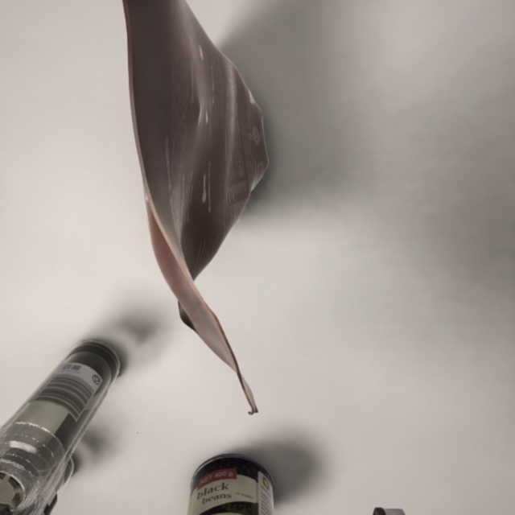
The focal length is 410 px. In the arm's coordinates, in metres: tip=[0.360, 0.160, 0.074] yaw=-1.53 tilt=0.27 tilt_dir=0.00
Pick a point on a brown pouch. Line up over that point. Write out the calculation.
Brown pouch: pixel (179, 120)
Going straight down, the gripper lands at: (219, 352)
Gap right in the picture ≈ -0.008 m
Gap up in the picture ≈ 0.092 m
Picture right, in the arm's axes = (cos(yaw), sin(yaw)) = (cos(-1.53), sin(-1.53)) = (0.041, -0.999)
Picture up, in the arm's axes = (-sin(yaw), cos(yaw)) = (0.999, 0.041)
Move = gap right * picture right + gap up * picture up = -0.008 * (0.041, -0.999) + 0.092 * (0.999, 0.041) = (0.092, 0.012) m
New position = tip + move = (0.360, 0.160) + (0.092, 0.012) = (0.452, 0.172) m
Length of the move = sqrt(0.092^2 + 0.012^2) = 0.093 m
Lined up before moving (within 0.02 m)? 0.093 >= 0.02, so no
